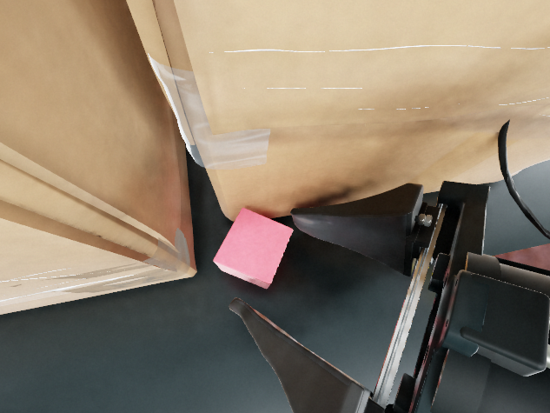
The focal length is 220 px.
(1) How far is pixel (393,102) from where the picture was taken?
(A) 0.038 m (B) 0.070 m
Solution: B
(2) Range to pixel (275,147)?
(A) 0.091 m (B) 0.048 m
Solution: A
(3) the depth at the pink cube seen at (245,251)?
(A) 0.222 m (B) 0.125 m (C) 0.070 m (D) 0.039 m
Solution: B
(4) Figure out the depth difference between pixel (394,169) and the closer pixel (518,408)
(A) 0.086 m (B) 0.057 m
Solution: A
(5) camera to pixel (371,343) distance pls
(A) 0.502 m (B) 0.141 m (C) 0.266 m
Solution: B
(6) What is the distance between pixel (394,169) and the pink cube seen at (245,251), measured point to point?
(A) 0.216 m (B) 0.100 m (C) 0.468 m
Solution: B
